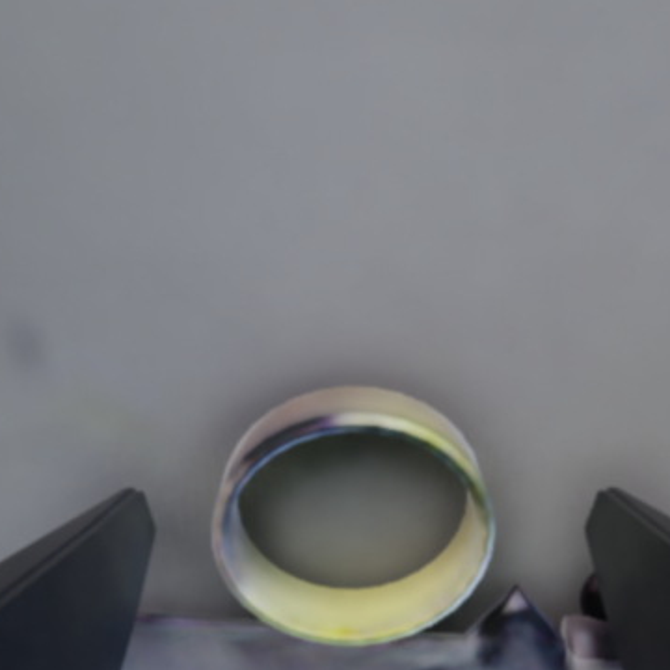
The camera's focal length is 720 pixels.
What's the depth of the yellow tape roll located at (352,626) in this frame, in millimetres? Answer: Approximately 116 mm.
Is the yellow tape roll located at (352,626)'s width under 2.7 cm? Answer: no
